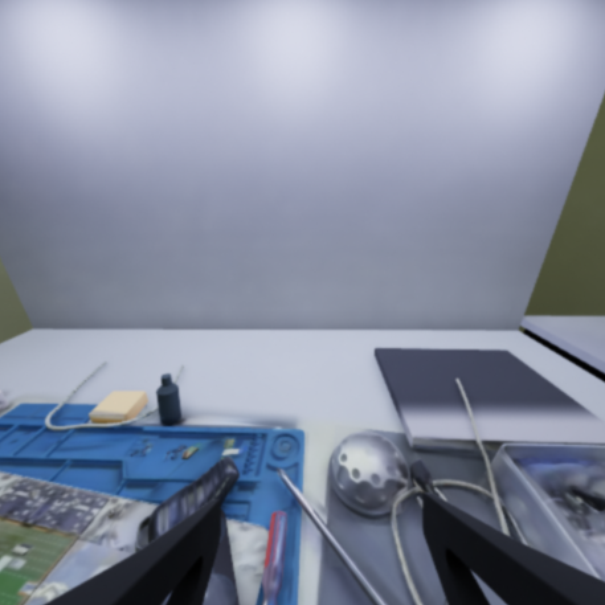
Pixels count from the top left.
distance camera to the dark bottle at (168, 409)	330 mm.
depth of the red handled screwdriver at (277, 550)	195 mm.
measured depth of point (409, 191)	478 mm.
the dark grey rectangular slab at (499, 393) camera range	357 mm.
